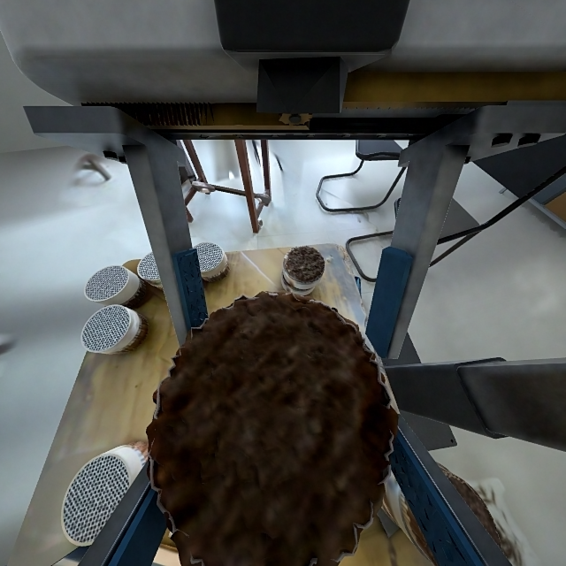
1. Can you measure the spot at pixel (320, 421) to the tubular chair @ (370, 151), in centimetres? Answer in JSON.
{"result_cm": 200}
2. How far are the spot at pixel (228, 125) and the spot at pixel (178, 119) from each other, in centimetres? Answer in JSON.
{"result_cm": 2}
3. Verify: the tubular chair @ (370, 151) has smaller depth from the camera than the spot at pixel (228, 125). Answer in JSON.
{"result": false}
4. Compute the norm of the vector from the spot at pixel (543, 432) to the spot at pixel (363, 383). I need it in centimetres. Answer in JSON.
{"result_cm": 49}
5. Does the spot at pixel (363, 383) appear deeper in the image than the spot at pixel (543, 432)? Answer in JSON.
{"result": false}
